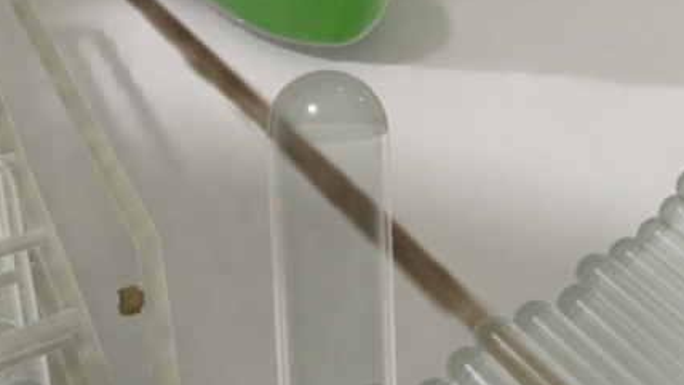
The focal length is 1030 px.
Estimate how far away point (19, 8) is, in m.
0.194
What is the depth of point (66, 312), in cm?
15.4
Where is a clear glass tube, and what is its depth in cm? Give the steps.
Pixel: (345, 280)
Edges: (274, 302), (393, 299)
Size in pixels = √((393 − 274)² + (302 − 299)²) = 119 px
Real size ≈ 1.1 cm
Depth = focal length × real size ÷ size in pixels = 1030 × 1.1 ÷ 119 = 9.5 cm
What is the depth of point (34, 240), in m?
0.163
